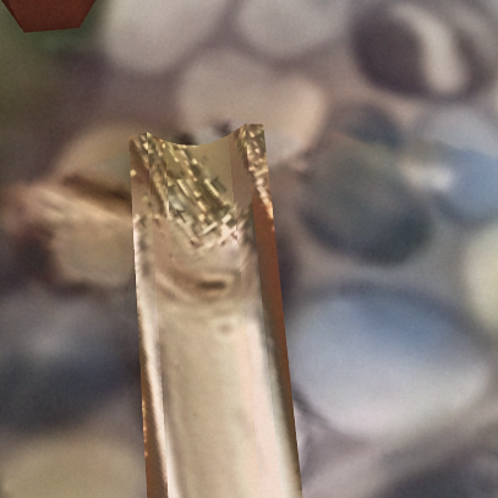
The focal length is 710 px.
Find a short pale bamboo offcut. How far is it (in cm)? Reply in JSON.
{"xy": [224, 286], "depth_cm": 18.6}
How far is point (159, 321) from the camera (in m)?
0.176
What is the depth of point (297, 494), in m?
0.164
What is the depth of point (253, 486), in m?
0.171
